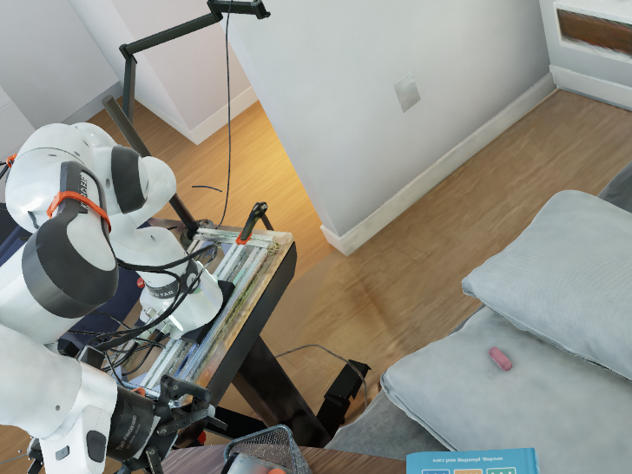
The light grey pillow located at (x=615, y=306) lies at roughly 1.26 meters from the camera.
The direct distance between the spot at pixel (x=365, y=276) and the light grey pillow located at (x=615, y=306) works out to 1.44 meters.
From the viewpoint of this photo, the spot at pixel (x=243, y=310) is 1.64 meters away.
Of the two, the spot at pixel (x=365, y=276) and the spot at pixel (x=598, y=270), the one nearest the camera is the spot at pixel (x=598, y=270).
In camera coordinates, the spot at pixel (x=140, y=359) has a depth of 1.65 meters.
